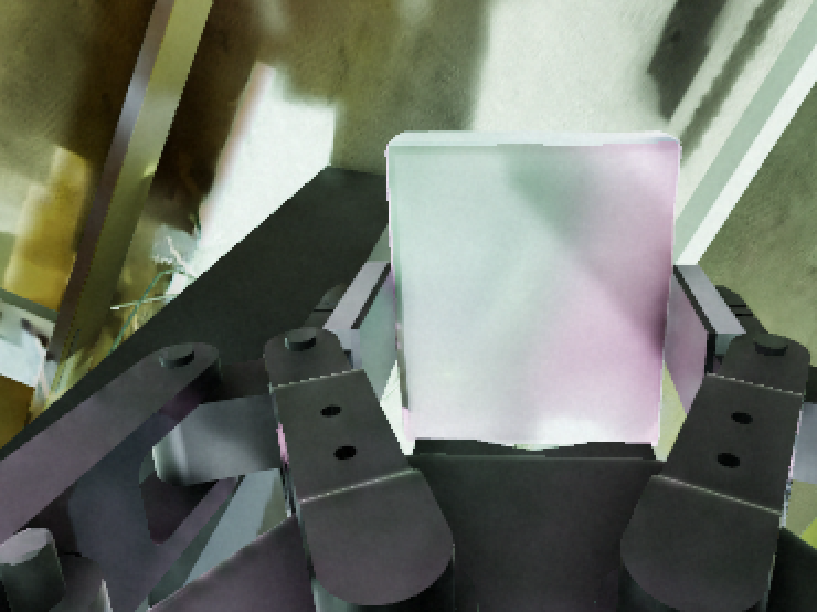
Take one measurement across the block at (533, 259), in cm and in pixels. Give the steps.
Actual size ≈ 7.2 cm
Endpoints: (533, 130), (533, 444)
Size in the image = 444 - 130 = 314 px
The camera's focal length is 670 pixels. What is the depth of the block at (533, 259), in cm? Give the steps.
Depth = focal length × actual size / size in the image = 670 × 7.2 / 314 = 15.4 cm
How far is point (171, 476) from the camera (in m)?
0.105
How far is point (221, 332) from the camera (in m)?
0.544
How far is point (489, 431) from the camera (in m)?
0.154
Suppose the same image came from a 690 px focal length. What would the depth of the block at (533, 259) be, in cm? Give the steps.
Depth = focal length × actual size / size in the image = 690 × 7.2 / 314 = 15.8 cm
